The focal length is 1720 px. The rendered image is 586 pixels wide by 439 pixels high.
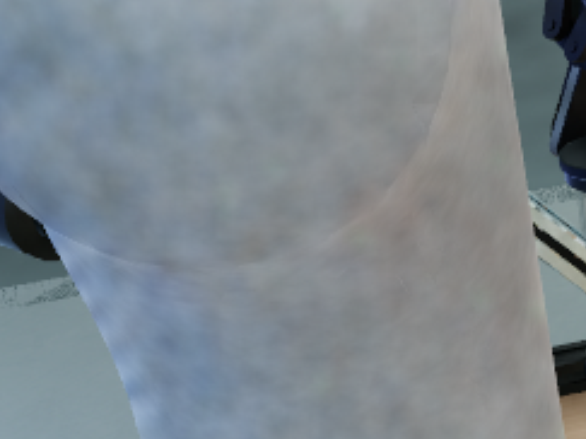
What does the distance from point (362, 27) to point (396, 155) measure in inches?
1.13

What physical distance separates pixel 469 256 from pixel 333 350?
0.118ft

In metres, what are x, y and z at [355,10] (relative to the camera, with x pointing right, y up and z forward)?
(0.010, 0.034, 0.285)

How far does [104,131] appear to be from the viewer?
29.0 centimetres

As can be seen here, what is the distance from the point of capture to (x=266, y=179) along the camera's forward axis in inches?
11.64

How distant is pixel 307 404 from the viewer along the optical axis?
15.14 inches

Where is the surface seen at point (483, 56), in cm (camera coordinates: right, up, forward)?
(3.8, 3.2, 34.0)

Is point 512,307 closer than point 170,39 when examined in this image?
No

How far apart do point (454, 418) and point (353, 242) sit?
0.276ft

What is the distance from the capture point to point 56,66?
0.939 ft

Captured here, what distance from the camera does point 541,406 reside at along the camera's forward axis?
42.8cm

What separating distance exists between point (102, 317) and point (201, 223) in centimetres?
9.9

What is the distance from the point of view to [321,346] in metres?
0.37

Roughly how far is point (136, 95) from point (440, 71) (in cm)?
5.4

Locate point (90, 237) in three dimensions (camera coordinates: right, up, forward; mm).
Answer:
(-36, -3, 315)

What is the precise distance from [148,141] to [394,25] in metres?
0.04

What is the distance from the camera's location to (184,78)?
283 millimetres

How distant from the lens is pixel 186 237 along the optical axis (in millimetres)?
307

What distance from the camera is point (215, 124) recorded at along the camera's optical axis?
287mm
